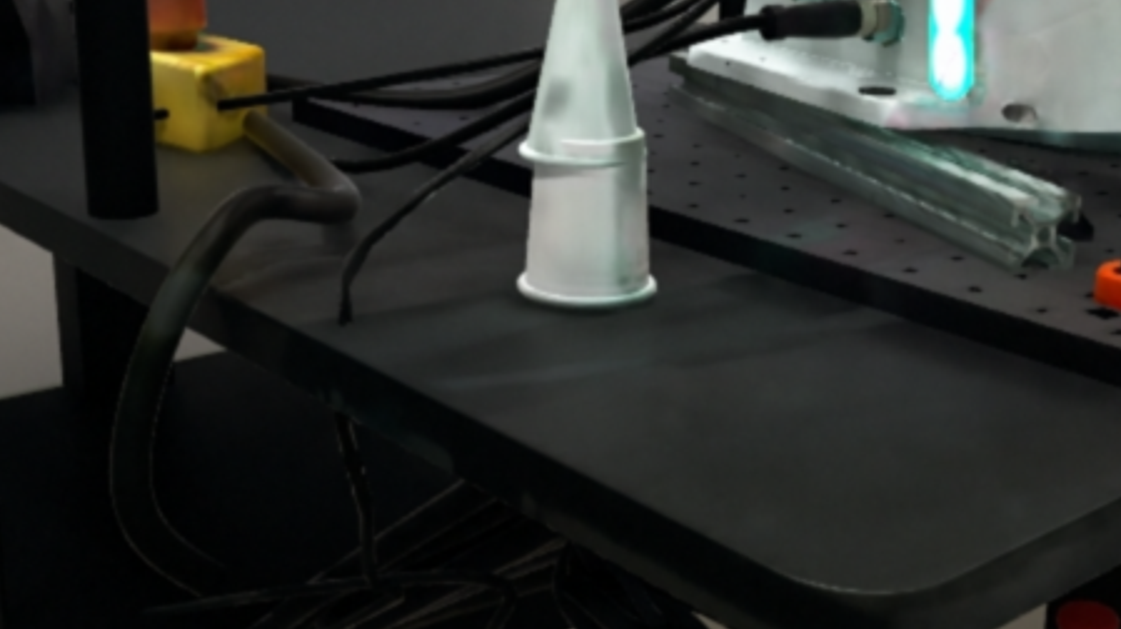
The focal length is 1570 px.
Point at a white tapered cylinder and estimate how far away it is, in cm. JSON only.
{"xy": [582, 225], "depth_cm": 48.6}
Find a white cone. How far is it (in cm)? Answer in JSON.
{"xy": [585, 38], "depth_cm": 47.8}
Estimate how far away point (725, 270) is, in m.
0.542
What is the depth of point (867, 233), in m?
0.551
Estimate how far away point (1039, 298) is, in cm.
48.4
